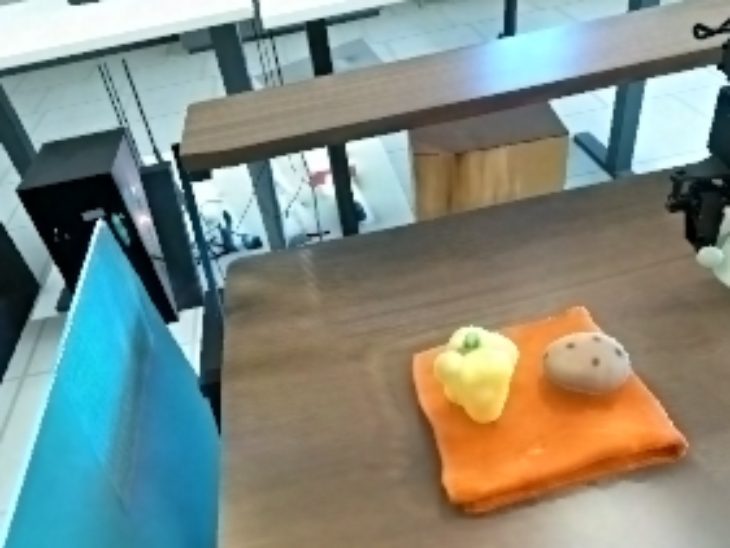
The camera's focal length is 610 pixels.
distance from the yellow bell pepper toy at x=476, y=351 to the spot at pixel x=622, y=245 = 10.3 inches
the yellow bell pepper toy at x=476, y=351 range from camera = 14.8 inches
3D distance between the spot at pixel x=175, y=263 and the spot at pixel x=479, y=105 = 13.5 inches
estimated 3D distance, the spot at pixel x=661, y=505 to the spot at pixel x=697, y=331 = 6.6 inches
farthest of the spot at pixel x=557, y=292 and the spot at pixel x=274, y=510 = the spot at pixel x=557, y=292
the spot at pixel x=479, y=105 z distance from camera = 21.8 inches
